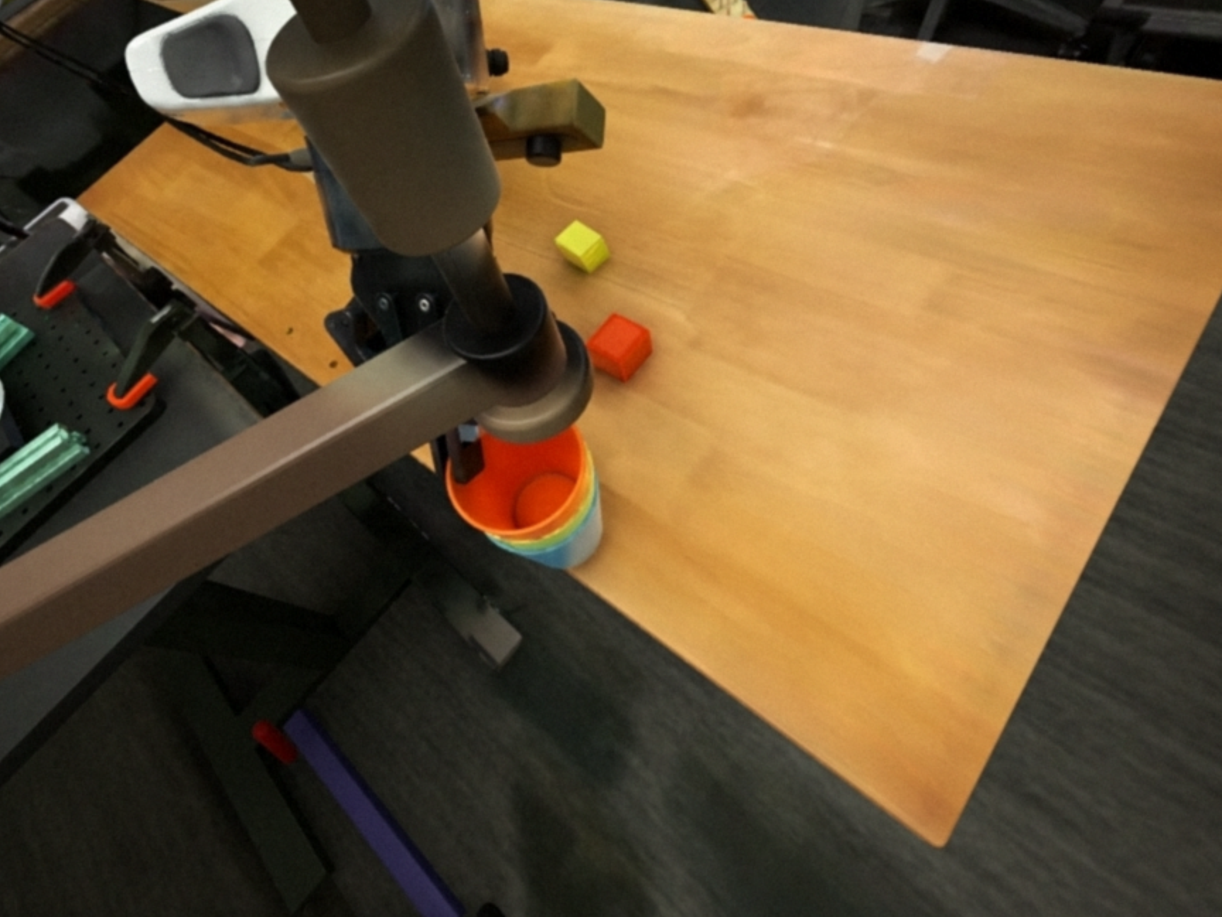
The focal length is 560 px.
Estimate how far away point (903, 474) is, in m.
0.363
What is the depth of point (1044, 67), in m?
0.477
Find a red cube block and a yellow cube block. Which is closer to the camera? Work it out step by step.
Red cube block: at (627, 350), depth ≈ 42.6 cm
Yellow cube block: at (582, 249), depth ≈ 48.5 cm
Compare the depths: 42.6 < 48.5
Closer to the camera: red cube block
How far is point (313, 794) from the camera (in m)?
1.087
